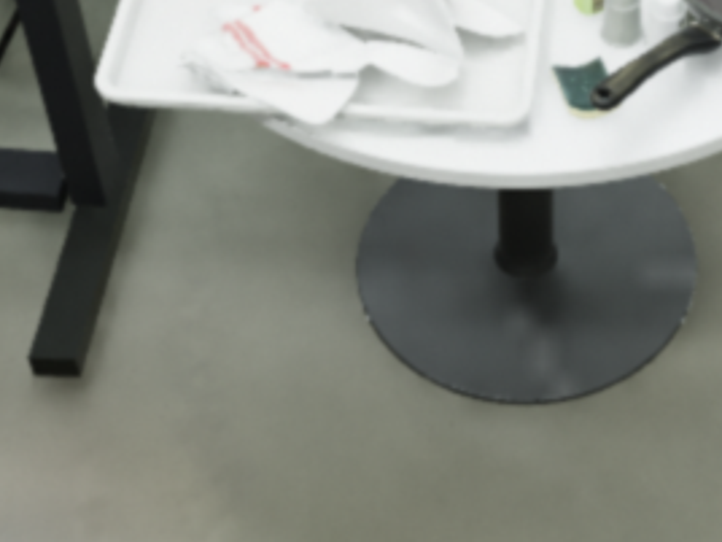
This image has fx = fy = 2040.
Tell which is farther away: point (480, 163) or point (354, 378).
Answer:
Looks like point (354, 378).
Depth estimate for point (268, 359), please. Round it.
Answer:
Around 2.8 m.
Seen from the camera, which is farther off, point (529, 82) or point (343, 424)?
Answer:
Point (343, 424), it's more distant.
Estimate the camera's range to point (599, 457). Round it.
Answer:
It's about 2.7 m away.
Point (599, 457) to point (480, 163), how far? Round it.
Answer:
It's about 0.8 m.
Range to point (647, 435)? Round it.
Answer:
Estimated at 2.7 m.
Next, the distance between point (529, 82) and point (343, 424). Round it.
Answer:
0.8 m
